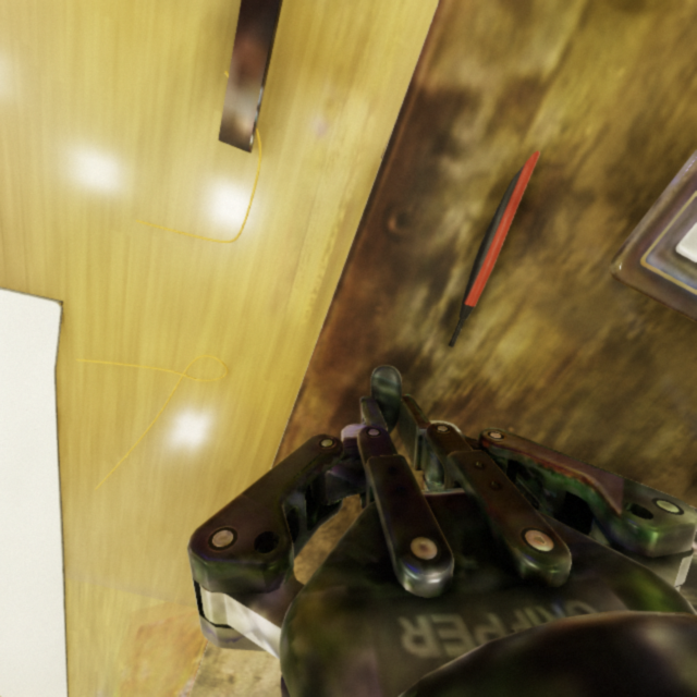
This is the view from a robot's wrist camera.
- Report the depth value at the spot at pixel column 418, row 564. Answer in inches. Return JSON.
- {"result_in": 2.5}
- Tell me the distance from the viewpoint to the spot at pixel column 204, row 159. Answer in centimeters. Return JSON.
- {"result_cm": 79.9}
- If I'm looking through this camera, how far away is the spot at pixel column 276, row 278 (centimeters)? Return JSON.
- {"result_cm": 91.8}
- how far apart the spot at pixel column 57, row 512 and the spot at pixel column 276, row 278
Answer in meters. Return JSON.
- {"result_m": 1.441}
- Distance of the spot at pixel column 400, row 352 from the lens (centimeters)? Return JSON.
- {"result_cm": 17.4}
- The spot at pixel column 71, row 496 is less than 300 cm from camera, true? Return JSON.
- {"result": true}
